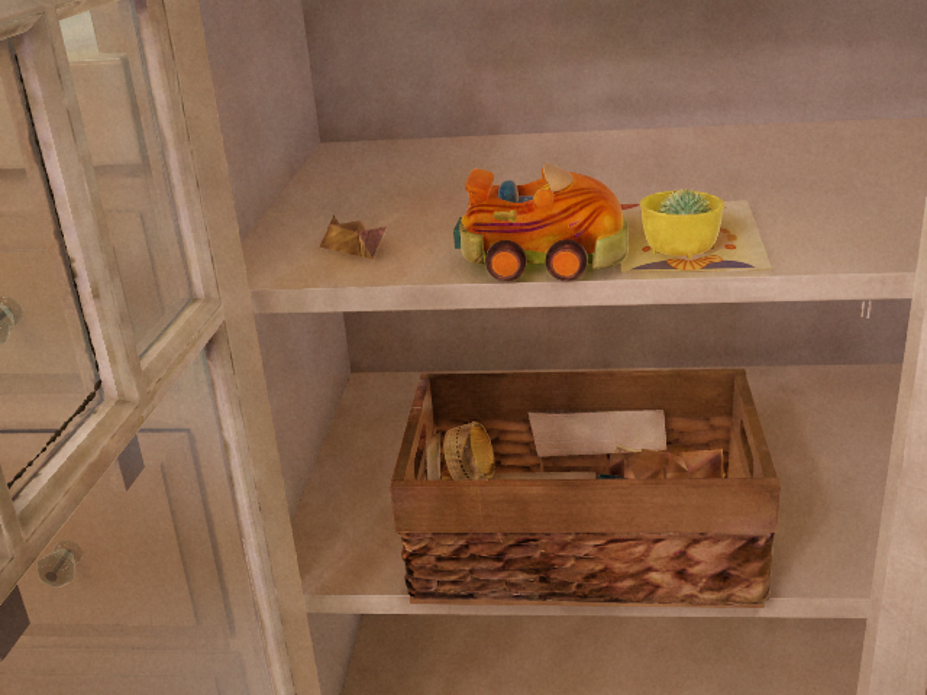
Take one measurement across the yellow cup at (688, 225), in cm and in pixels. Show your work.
Actual size ≈ 5.4 cm
Opposite edges: (643, 225), (719, 225)
Apparent size = 719 − 643 = 76 px
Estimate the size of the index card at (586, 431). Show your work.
Actual size ≈ 12.1 cm
Opposite edges: (533, 434), (664, 428)
Apparent size = √((664 − 533)² + (434 − 428)²) = 131 px
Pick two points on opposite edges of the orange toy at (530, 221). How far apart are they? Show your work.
Actual size ≈ 12.4 cm
Opposite edges: (456, 223), (625, 220)
Apparent size = √((625 − 456)² + (223 − 220)²) = 169 px
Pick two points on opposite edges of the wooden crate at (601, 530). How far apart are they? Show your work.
Actual size ≈ 29.6 cm
Opposite edges: (389, 488), (780, 488)
Apparent size = 780 − 389 = 391 px
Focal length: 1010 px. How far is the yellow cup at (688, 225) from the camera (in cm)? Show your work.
Distance from the camera = focal length × actual size / apparent size = 1010 × 5.4 / 76 = 71.8 cm
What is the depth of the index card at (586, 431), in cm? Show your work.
Distance from the camera = focal length × actual size / apparent size = 1010 × 12.1 / 131 = 93.3 cm
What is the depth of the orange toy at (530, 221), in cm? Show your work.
Distance from the camera = focal length × actual size / apparent size = 1010 × 12.4 / 169 = 74.1 cm
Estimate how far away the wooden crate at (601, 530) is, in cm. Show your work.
Distance from the camera = focal length × actual size / apparent size = 1010 × 29.6 / 391 = 76.5 cm
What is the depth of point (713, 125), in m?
1.05
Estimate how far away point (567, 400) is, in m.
0.94
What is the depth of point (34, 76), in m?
0.46
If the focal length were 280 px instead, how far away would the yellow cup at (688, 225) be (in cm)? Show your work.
Distance from the camera = focal length × actual size / apparent size = 280 × 5.4 / 76 = 19.9 cm
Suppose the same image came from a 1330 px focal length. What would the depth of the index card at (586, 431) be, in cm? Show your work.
Distance from the camera = focal length × actual size / apparent size = 1330 × 12.1 / 131 = 122.8 cm
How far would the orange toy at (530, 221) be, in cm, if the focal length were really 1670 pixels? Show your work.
Distance from the camera = focal length × actual size / apparent size = 1670 × 12.4 / 169 = 122.5 cm
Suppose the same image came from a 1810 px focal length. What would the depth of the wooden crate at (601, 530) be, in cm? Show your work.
Distance from the camera = focal length × actual size / apparent size = 1810 × 29.6 / 391 = 137.0 cm
